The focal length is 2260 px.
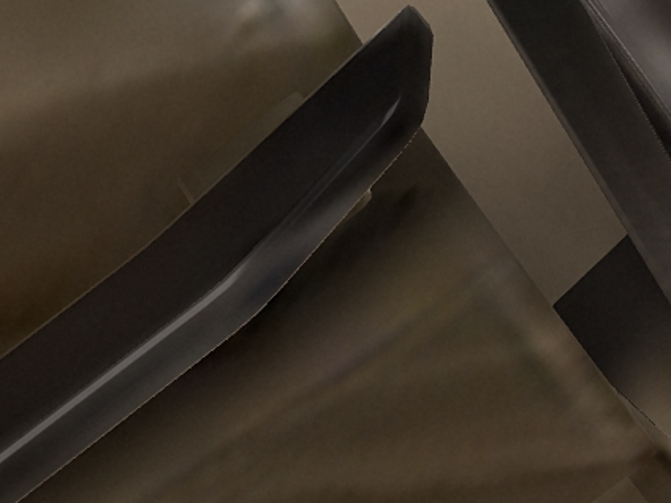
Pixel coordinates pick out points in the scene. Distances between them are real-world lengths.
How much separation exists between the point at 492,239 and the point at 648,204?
0.107 ft

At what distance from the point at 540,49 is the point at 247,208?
2.17 inches

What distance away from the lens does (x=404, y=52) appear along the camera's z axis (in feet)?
0.756

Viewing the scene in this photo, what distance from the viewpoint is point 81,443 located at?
0.737ft

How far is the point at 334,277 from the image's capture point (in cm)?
25.9

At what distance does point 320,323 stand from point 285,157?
1.50 inches

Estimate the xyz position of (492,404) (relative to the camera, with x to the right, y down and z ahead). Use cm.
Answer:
(2.0, 1.9, 28.6)

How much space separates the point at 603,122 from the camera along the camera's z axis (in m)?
0.279

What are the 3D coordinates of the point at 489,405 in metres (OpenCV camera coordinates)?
(0.019, 0.019, 0.286)

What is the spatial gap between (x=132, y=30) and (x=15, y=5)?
0.52 inches

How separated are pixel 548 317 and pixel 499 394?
12 mm

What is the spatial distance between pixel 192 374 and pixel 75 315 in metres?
0.032

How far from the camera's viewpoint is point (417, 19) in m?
0.233

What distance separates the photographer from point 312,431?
27.4cm

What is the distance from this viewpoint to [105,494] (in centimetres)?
26.4

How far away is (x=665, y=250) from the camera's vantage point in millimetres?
298

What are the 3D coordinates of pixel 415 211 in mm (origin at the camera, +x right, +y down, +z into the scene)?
(9, -5, 258)

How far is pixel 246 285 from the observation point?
224mm
